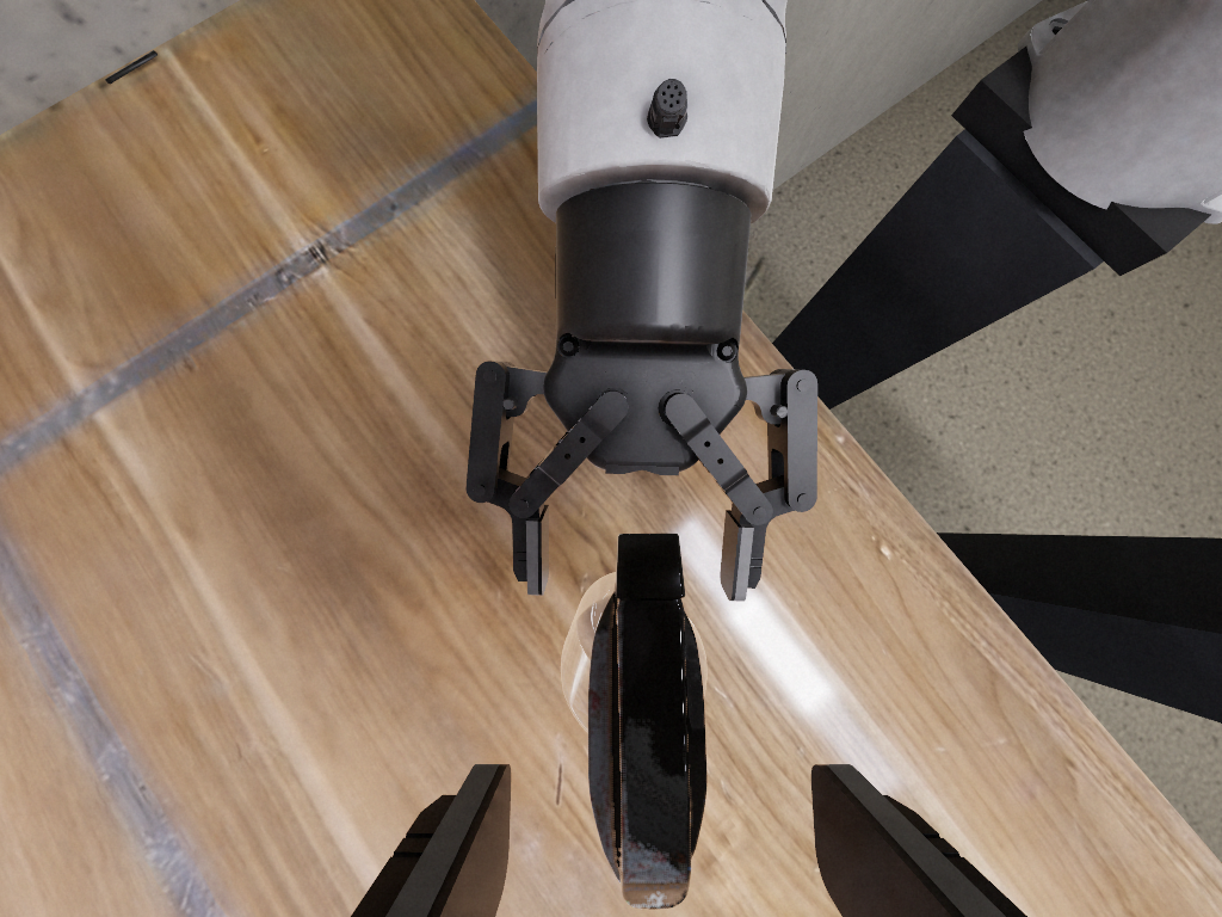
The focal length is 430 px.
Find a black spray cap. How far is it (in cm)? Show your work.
Location: (662, 834)
Edge pixels: (647, 534), (647, 909)
Size in the image = 909 − 534 = 375 px
Actual size ≈ 8.4 cm
Depth = focal length × actual size / size in the image = 430 × 8.4 / 375 = 9.6 cm
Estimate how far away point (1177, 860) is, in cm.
24.9
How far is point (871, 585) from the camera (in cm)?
27.2
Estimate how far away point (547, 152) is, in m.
0.14
